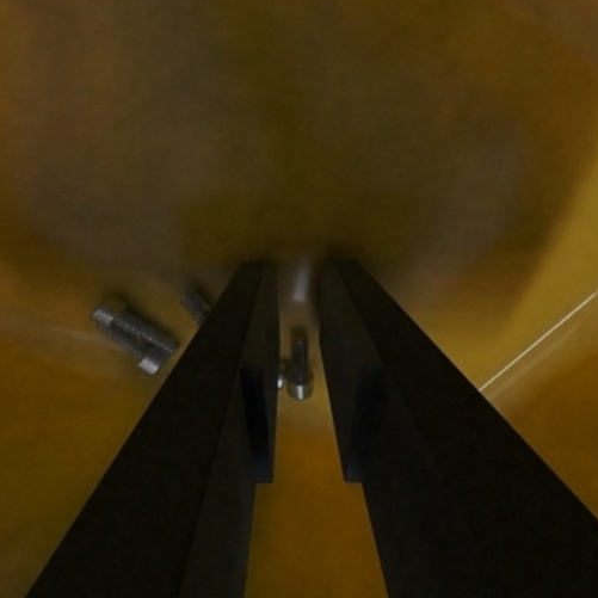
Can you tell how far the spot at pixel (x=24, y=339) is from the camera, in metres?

0.069 metres.

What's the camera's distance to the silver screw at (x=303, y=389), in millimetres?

78 millimetres.

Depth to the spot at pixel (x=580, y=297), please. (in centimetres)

7.5 centimetres.

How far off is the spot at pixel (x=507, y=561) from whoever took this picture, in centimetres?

1.7 centimetres.

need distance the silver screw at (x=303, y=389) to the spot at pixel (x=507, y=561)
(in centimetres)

6.4 centimetres.

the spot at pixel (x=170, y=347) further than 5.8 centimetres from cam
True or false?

True.

